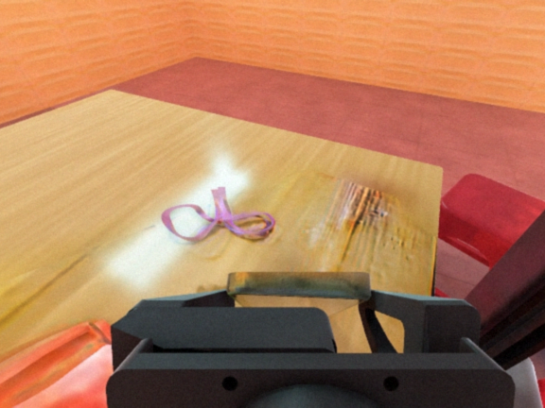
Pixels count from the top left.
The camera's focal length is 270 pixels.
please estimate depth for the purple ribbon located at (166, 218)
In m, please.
~0.387 m
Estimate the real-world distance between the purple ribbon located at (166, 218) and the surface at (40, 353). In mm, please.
~185 mm
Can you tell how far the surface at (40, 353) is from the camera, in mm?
~255 mm
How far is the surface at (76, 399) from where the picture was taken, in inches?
~8.2 in
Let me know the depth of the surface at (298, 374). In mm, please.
~66 mm
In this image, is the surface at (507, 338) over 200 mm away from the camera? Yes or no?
yes
